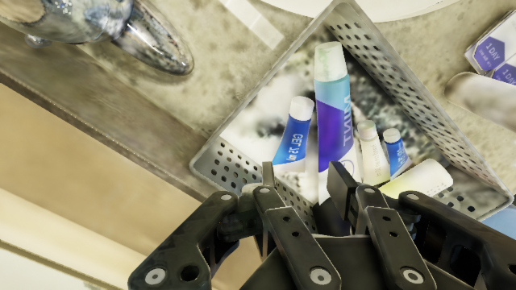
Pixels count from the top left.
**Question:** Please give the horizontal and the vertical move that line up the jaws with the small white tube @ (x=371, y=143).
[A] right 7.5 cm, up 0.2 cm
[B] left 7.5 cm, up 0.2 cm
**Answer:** [A] right 7.5 cm, up 0.2 cm

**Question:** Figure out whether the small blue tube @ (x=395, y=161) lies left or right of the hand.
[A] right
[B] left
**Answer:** [A] right

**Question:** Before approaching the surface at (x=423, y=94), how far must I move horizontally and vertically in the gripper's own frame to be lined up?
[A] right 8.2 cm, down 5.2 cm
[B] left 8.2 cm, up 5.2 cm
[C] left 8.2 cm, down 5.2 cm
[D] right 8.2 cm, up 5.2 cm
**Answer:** [D] right 8.2 cm, up 5.2 cm

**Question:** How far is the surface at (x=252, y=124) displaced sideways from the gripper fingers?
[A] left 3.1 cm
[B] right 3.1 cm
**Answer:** [A] left 3.1 cm

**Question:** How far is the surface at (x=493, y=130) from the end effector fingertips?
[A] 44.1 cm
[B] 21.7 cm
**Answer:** [B] 21.7 cm

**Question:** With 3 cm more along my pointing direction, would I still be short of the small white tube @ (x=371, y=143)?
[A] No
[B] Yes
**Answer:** [B] Yes

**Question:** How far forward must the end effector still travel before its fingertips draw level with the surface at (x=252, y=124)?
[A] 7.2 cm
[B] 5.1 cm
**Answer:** [A] 7.2 cm

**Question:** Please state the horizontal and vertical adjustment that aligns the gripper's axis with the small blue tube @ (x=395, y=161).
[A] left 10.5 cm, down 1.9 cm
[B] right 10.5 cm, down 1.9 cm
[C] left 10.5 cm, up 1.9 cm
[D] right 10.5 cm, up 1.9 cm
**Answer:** [B] right 10.5 cm, down 1.9 cm

